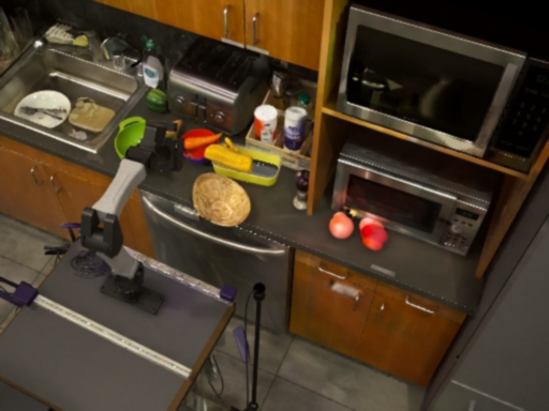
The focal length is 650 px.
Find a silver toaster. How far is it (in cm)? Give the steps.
Position in the image: (211, 99)
Edges: (201, 124), (232, 48)
Apparent size = √((232 - 201)² + (124 - 48)²) = 82 px
Physical size ≈ 30.1 cm
Distance from the camera = focal length × physical size / apparent size = 650 × 30.1 / 82 = 238.6 cm
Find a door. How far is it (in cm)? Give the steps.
Position in the image: (337, 326)
Edges: (291, 296), (365, 324)
Apparent size = √((365 - 291)² + (324 - 296)²) = 79 px
Physical size ≈ 29.9 cm
Distance from the camera = focal length × physical size / apparent size = 650 × 29.9 / 79 = 246.0 cm
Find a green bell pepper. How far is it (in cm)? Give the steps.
Position in the image: (158, 104)
Edges: (155, 87), (157, 112)
Apparent size = √((157 - 155)² + (112 - 87)²) = 25 px
Physical size ≈ 9.1 cm
Distance from the camera = focal length × physical size / apparent size = 650 × 9.1 / 25 = 236.6 cm
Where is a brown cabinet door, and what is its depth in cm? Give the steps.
Position in the image: (424, 343)
Edges: (365, 325), (442, 355)
Apparent size = √((442 - 365)² + (355 - 325)²) = 83 px
Physical size ≈ 29.5 cm
Distance from the camera = focal length × physical size / apparent size = 650 × 29.5 / 83 = 231.0 cm
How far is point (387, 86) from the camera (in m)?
1.600
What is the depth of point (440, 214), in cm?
198.9
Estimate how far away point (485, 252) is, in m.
2.022
